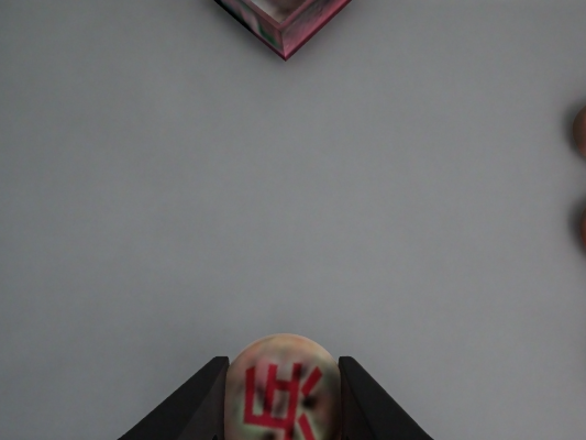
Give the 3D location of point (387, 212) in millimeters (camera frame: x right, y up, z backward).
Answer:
(36, 3, -147)

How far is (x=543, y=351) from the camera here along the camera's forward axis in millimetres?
136

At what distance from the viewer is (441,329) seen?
13.8 centimetres

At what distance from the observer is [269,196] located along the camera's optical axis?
0.491ft

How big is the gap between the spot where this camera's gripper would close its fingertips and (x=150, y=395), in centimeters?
7.7

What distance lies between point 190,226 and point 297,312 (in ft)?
0.171

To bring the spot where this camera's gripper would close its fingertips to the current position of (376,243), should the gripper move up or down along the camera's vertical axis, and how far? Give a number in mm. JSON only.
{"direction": "up", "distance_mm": 26}

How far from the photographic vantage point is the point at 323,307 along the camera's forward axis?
5.55 inches

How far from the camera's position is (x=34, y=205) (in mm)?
151

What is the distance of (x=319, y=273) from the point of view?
14.3 cm

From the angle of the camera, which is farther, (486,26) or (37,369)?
(486,26)

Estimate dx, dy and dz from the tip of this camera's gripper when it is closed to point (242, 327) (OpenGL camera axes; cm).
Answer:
(-1.6, -0.4, -5.6)

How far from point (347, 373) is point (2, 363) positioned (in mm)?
137

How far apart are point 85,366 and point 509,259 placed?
16.0 centimetres

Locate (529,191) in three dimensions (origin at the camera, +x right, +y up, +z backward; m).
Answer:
(0.091, 0.011, -0.148)

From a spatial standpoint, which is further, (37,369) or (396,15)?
(396,15)

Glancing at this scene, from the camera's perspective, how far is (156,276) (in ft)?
0.475

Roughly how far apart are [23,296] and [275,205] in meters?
0.100

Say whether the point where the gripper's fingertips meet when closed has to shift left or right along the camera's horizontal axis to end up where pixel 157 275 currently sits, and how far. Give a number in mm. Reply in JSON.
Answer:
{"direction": "left", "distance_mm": 49}

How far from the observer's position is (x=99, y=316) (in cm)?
14.2

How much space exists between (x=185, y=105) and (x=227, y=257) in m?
0.066

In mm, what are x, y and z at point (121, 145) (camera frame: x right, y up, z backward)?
(-69, 30, -155)

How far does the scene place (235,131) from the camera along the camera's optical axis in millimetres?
155

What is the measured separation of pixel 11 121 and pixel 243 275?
115 millimetres
